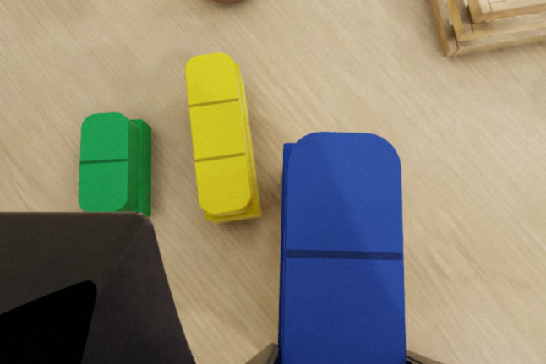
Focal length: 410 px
(1) Check the length of the yellow building block near (230, 165). No need to be exact.
Solution: 0.10 m
(2) What depth does the camera see the yellow building block near (230, 165) at? No need to be exact.
Solution: 0.22 m
